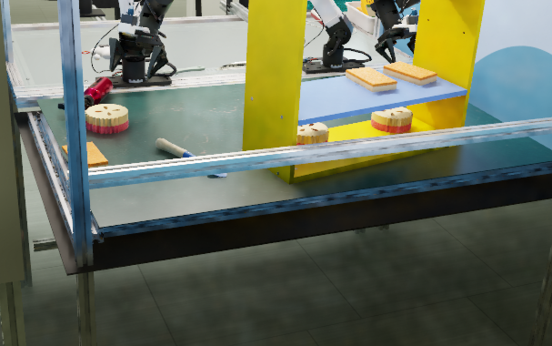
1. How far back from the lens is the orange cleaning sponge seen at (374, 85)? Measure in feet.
6.0
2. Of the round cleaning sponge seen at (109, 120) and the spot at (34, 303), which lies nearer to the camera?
round cleaning sponge seen at (109, 120)
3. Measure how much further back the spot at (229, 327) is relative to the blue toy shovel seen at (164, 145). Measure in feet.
2.3
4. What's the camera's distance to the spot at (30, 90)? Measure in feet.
7.0
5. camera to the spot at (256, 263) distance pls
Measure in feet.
9.4
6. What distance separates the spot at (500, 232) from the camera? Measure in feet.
10.4
